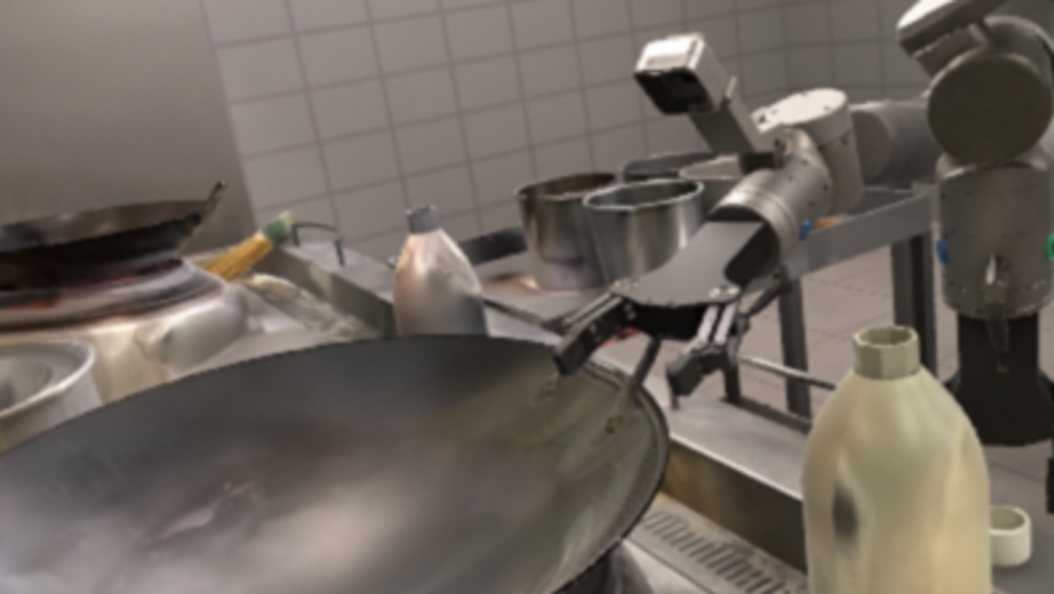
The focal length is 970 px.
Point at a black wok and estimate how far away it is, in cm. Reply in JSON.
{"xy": [258, 581], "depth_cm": 66.8}
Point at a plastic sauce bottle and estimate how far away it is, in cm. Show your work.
Pixel: (421, 276)
Edges: (395, 271), (473, 271)
Apparent size = 473 - 395 = 78 px
Physical size ≈ 7.3 cm
Depth = focal length × physical size / apparent size = 970 × 7.3 / 78 = 90.8 cm
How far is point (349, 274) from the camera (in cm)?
164.0
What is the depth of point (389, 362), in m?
0.797
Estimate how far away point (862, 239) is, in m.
1.535
